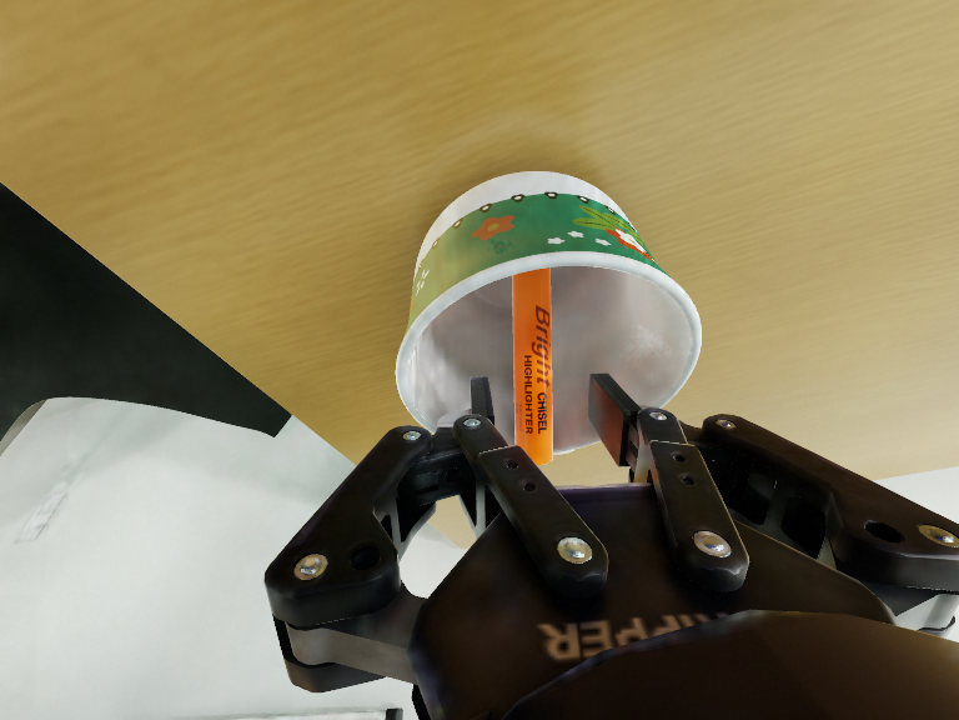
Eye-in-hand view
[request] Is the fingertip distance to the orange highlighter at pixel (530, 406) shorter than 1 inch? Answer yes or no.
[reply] yes
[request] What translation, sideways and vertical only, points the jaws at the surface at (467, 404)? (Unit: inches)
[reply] left by 1.2 inches; down by 0.7 inches
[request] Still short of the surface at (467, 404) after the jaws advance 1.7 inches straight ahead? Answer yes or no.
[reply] no
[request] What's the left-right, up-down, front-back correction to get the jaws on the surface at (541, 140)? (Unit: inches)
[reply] right by 0.2 inches; up by 4.1 inches; forward by 1.7 inches
